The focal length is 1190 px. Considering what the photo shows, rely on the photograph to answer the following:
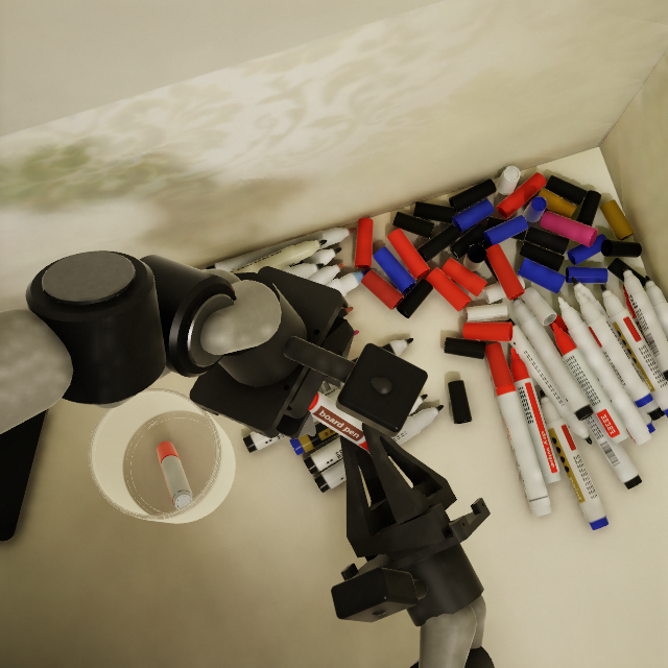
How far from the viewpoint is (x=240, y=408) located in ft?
2.417

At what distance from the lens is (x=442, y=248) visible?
3.569 feet

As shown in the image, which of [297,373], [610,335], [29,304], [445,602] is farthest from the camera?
[610,335]

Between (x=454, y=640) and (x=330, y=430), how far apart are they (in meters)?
0.272

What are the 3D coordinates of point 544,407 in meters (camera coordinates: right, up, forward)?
(0.188, -0.066, 1.063)

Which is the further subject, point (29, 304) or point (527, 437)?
point (527, 437)

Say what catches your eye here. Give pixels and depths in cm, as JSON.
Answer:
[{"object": "white cap", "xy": [491, 314], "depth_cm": 107.5}, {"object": "white marker", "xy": [638, 356], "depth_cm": 105.4}, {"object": "blue cap", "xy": [582, 277], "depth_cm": 108.1}]

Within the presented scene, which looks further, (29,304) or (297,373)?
(297,373)

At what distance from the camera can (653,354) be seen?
3.450 feet

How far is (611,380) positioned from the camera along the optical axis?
1049mm

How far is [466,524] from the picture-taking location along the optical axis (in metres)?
0.822

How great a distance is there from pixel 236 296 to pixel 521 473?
467 mm

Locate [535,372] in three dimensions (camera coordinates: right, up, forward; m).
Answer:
(0.181, -0.034, 1.068)

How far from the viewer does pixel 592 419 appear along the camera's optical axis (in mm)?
1058

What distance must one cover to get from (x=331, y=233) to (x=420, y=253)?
3.31 inches

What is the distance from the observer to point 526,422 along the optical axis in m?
1.062

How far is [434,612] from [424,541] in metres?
0.053

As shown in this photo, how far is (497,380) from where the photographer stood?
41.91 inches
